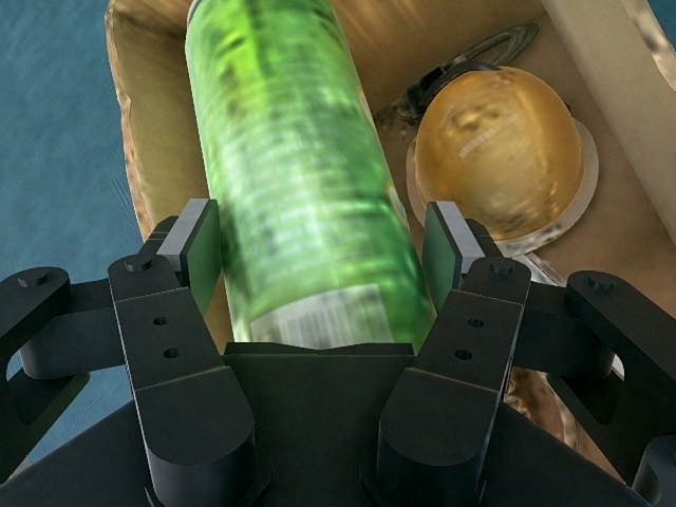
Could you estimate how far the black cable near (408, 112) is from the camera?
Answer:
287 millimeters
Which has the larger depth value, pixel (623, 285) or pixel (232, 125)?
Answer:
pixel (232, 125)
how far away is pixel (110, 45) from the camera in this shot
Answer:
191 millimeters
